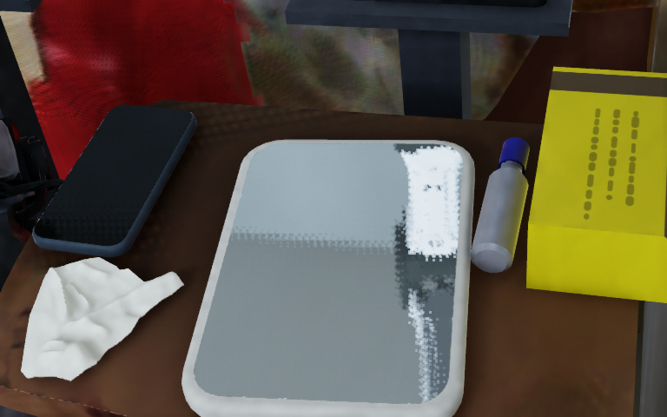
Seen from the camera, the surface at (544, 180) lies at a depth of sixty-five centimetres.
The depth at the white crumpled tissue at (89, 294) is sixty-eight centimetres.
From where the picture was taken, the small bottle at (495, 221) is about sixty-seven centimetres away.
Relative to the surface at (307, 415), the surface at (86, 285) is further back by ten centimetres.
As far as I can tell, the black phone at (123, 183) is seventy-five centimetres from the camera.
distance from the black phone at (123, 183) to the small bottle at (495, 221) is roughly twenty-six centimetres
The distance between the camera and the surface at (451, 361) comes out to sixty centimetres.
